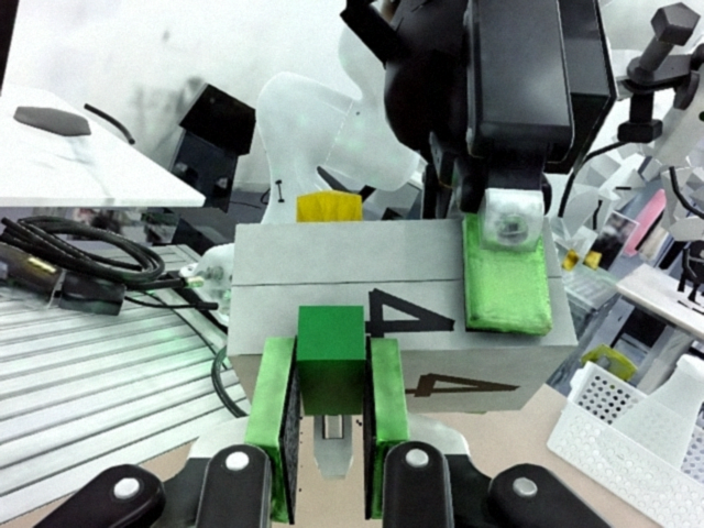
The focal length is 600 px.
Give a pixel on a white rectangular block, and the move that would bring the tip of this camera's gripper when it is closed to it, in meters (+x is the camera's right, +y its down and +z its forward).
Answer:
(438, 248), offset (0.032, -0.033, 0.031)

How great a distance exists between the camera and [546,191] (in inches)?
7.00

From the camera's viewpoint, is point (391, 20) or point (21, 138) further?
point (21, 138)

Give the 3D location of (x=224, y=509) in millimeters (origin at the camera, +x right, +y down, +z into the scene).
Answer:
(-21, 41, 101)

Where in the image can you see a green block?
[331, 350]

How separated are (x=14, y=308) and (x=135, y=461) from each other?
307 millimetres

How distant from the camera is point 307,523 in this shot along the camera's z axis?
47.4 cm

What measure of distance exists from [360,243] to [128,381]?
2.196ft

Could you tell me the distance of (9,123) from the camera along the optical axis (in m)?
1.198

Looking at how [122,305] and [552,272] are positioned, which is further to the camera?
[122,305]

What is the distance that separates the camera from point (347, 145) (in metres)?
0.860

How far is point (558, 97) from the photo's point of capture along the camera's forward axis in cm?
16.8

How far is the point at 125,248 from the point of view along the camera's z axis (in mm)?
1021

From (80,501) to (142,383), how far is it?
2.365 feet

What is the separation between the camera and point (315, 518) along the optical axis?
482 mm

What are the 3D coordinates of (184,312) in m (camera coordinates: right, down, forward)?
(-0.269, 0.079, 0.961)

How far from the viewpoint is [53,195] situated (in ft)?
3.233

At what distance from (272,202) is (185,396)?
0.314 meters

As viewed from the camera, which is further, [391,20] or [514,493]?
[391,20]

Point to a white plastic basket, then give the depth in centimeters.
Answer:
[572,438], 74.2 centimeters
